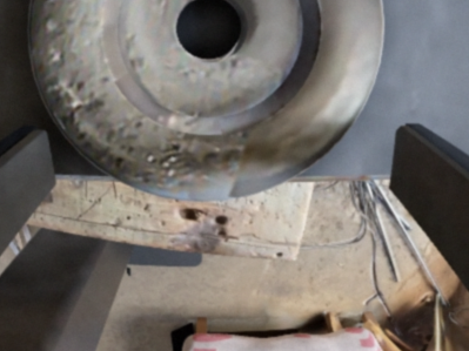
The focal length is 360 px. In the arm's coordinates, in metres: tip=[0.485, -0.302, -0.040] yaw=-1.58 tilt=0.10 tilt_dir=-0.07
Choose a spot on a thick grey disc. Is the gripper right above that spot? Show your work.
Thick grey disc: pixel (323, 29)
Where the gripper would land: (222, 152)
Offset right in the image ~ 0.023 m
Offset up in the image ~ 0.028 m
Image right, in the arm's axes = (cos(yaw), sin(yaw)) = (cos(-1.58), sin(-1.58)) = (-0.009, -1.000)
Image up, in the arm's axes = (-sin(yaw), cos(yaw)) = (1.000, -0.009)
Move = offset right * image right + offset up * image up = 0.023 * (-0.009, -1.000) + 0.028 * (1.000, -0.009) = (0.028, -0.023) m
New position = tip + move = (0.485, -0.302) + (0.028, -0.023) = (0.513, -0.325) m
Distance to move = sqrt(0.028**2 + (-0.023)**2) = 0.036 m
Lined up (within 0.02 m)? 0.036 >= 0.02, so no
